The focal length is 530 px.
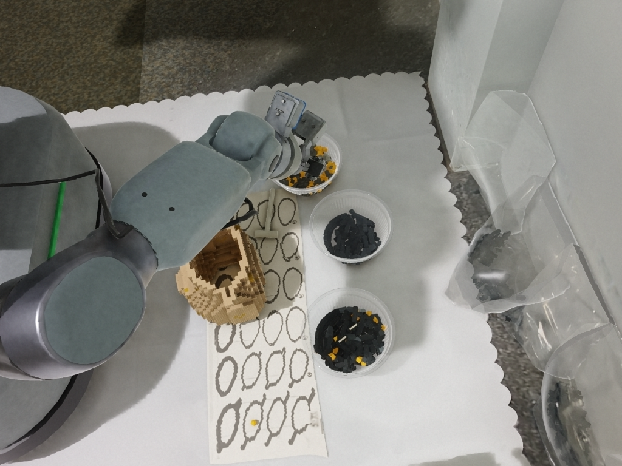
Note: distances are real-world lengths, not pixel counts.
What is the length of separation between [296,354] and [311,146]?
0.41 meters

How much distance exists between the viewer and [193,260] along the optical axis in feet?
2.83

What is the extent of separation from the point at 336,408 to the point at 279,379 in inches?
3.97

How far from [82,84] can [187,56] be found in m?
0.25

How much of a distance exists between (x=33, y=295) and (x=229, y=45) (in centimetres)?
98.0

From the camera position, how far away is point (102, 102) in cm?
118.3

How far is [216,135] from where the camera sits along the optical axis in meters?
0.68

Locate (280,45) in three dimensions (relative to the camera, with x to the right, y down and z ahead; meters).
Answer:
(-0.071, -0.442, 1.235)

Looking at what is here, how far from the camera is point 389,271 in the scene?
929 millimetres

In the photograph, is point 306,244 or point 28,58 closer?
point 306,244

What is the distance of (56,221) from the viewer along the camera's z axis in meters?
0.76

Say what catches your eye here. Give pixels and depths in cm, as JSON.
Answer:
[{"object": "clear bowl", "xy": [311, 314], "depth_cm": 85.0}, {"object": "empty clear bag", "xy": [486, 148], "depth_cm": 87.1}]

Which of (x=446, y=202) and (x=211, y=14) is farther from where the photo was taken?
(x=211, y=14)

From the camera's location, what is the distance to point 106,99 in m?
1.19

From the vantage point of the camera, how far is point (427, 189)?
100.8 cm

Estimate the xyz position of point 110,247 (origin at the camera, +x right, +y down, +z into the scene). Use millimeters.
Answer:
(-177, 13, 465)

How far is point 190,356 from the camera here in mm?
877

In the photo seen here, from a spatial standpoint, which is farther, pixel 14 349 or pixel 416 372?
pixel 416 372
